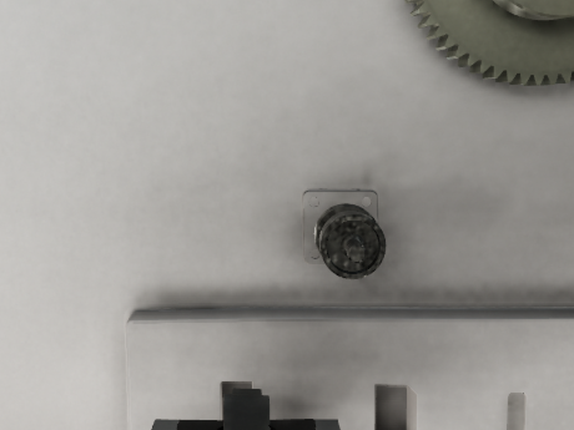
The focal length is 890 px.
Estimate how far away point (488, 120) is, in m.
0.21
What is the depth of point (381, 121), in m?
0.21
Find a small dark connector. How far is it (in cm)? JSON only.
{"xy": [336, 228], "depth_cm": 18.4}
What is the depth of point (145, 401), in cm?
20.7
